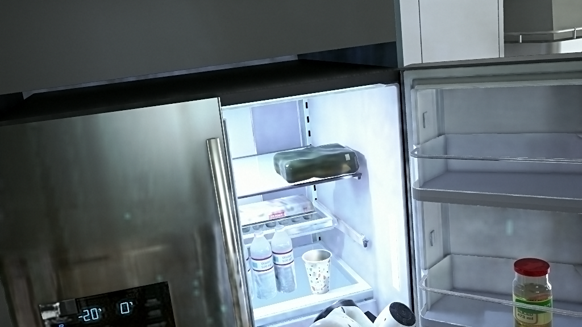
> Ranking the egg carton at (269, 216) and pixel (245, 82) by distance from the camera, which comes out farther?
egg carton at (269, 216)
> Please determine how far apart the water bottle at (281, 266) and the egg carton at (269, 216) are. Answer in metres. Leave out the unit.
0.16
> Work out how far the jar at (536, 289) is from the camera's viewpoint. Answer in metres. Leave out the unit.
1.06
> The water bottle at (281, 266) closer than 2 m to the lens?
yes
> What is the depth separation between pixel (158, 214) and pixel (377, 96), the farther of the two in metres? Leave out the unit.
0.32
